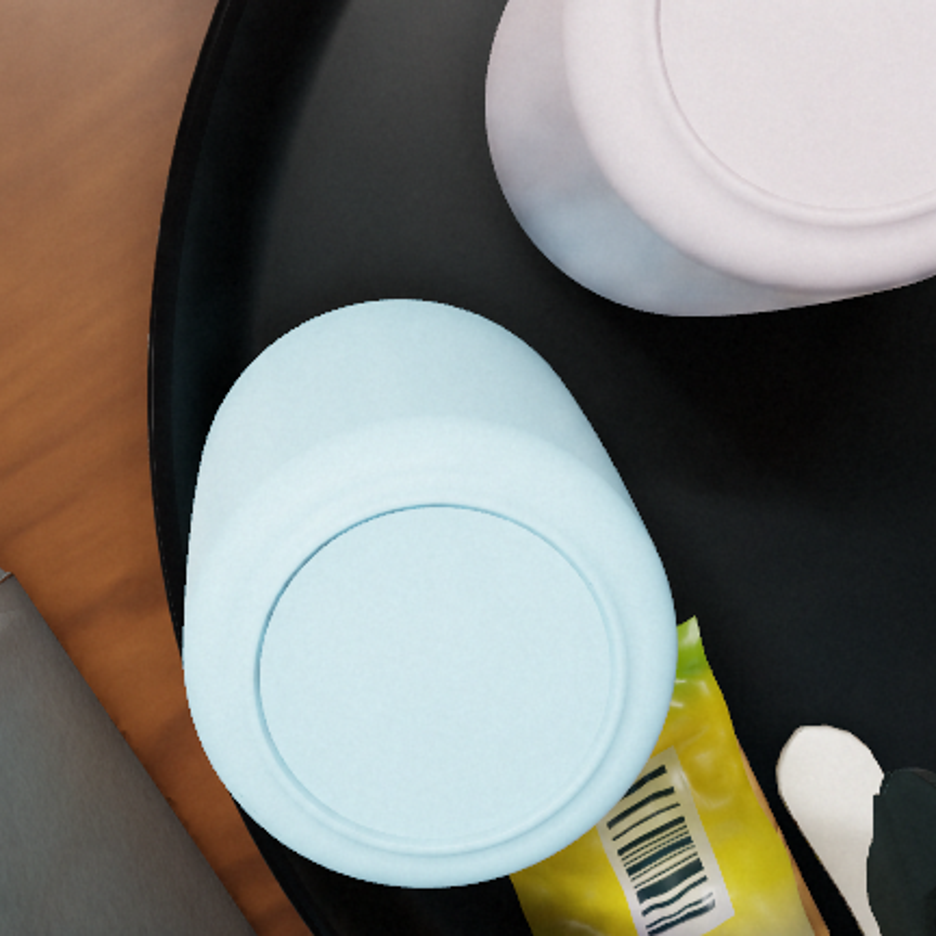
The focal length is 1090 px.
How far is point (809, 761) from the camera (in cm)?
21.0
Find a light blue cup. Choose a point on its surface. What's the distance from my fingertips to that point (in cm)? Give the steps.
Where the fingertips would meet: at (411, 835), depth ≈ 10.2 cm
Light blue cup: at (477, 527), depth ≈ 11.8 cm
Ahead = object depth - fingertip depth = 11.8 - 10.2 = 1.6 cm
Right of the fingertips ≈ 0.8 cm
Down from the fingertips ≈ -2.8 cm
Total distance = √(ahead² + right² + down²) = √(1.6² + 0.8² + (-2.8)²) = 3.3 cm
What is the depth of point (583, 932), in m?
0.210
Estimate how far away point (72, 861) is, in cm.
19.9
